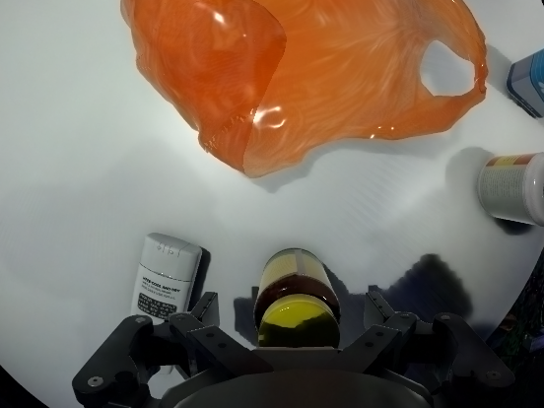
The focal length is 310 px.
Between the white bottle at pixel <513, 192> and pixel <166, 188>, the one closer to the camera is the white bottle at pixel <513, 192>.
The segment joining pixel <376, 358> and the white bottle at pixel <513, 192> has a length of 181 mm.
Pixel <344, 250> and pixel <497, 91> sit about 213 mm from each other.
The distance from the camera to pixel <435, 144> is 234 mm.
